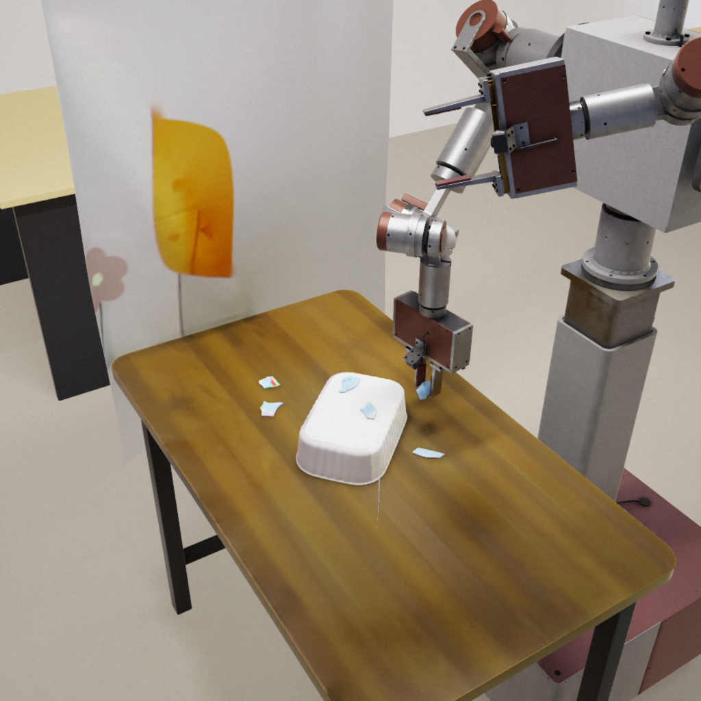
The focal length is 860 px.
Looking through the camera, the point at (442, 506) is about 1.44 m away.
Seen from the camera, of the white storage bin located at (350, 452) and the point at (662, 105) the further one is the white storage bin located at (350, 452).
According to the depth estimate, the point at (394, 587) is 1.30 m from the camera.
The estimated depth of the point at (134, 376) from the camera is 1.75 m.
